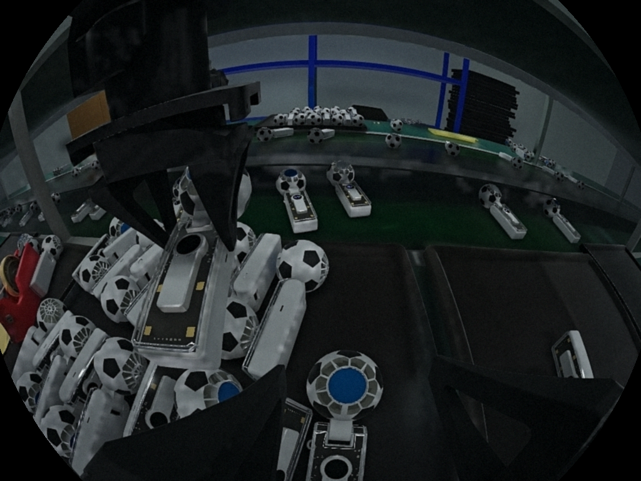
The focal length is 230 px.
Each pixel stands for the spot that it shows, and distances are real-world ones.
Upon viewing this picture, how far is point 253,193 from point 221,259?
41.2cm

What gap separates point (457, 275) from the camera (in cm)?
30.6

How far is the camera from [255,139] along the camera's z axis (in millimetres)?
914

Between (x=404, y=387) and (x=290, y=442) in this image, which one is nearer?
(x=290, y=442)

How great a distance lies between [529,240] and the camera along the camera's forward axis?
39.4 centimetres

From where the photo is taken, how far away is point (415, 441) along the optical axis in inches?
5.70

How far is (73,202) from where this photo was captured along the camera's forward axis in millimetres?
564

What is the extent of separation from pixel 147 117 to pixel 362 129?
41.06 inches

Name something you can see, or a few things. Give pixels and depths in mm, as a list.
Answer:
- white soccer ball gadget (275,332): 196 mm
- grey post (62,232): 347 mm

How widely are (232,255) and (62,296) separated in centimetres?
42.6

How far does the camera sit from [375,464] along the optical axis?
0.432 feet

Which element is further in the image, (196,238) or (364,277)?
(364,277)

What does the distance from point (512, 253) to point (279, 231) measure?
0.437 meters

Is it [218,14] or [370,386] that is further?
[370,386]

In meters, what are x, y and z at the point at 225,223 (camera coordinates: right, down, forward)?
(-0.051, -0.009, 0.118)

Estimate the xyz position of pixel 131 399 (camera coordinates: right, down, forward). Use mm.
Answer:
(-208, 175, 153)

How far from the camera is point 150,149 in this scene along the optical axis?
7.5 centimetres

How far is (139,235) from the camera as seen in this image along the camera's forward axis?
0.952 ft
